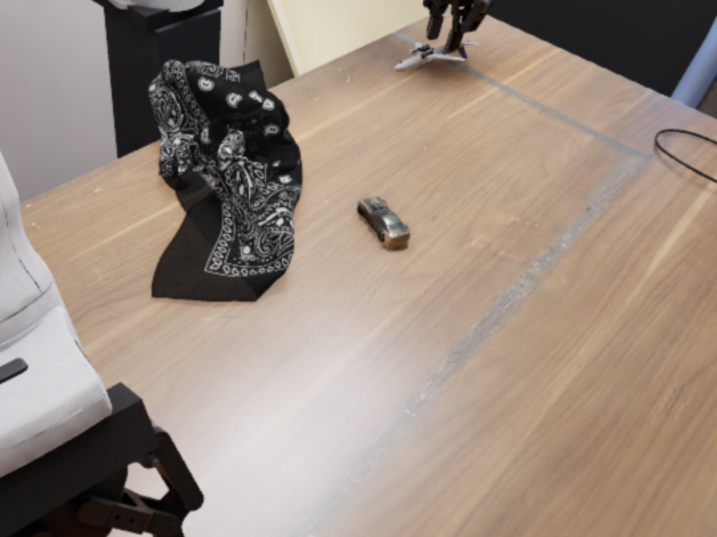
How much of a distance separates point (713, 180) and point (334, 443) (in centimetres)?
70.9

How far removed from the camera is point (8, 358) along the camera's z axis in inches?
10.65

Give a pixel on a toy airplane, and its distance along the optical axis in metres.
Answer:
(422, 57), 1.087 metres

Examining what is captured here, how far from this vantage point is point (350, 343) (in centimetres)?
67.4

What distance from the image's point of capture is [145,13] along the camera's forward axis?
1.03 metres

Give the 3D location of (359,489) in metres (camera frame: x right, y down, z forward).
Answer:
(0.000, 0.186, 0.565)

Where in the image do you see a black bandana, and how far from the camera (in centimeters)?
(213, 257), 71.9 centimeters

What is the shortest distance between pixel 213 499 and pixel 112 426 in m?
0.28

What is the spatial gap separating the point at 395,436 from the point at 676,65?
2054mm

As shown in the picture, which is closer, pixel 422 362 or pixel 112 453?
pixel 112 453

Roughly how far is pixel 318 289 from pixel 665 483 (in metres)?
0.37

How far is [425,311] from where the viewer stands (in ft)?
2.37

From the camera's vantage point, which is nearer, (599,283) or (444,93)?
(599,283)

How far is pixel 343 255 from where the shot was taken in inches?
30.00

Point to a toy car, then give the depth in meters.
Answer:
(379, 214), 0.791 meters

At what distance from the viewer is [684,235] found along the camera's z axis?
90.1 cm

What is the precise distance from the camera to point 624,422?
66.9cm

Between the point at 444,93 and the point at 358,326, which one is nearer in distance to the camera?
the point at 358,326

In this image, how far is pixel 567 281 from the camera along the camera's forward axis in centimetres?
79.9

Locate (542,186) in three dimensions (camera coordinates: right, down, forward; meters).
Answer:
(0.244, -0.109, 0.926)
